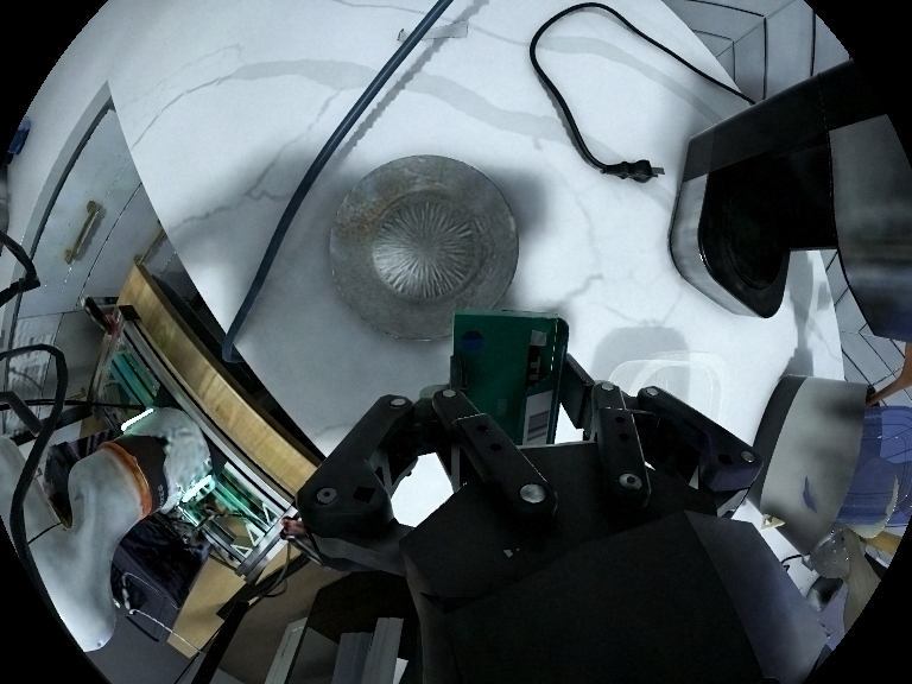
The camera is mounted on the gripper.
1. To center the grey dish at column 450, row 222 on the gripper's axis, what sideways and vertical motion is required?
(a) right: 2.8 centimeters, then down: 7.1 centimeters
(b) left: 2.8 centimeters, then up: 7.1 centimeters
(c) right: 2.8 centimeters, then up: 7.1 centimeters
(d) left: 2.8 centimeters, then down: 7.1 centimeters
b
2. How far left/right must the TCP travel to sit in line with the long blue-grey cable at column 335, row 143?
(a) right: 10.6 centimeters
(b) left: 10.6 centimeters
b
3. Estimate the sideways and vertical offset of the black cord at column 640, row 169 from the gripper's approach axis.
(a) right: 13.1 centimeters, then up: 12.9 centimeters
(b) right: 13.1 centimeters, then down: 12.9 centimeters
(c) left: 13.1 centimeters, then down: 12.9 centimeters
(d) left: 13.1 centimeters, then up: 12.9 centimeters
a
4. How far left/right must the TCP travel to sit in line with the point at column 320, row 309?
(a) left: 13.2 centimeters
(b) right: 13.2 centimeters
a
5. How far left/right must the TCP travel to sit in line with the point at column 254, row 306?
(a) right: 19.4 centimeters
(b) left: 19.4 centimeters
b
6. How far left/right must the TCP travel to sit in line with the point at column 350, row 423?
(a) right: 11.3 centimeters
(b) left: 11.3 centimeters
b
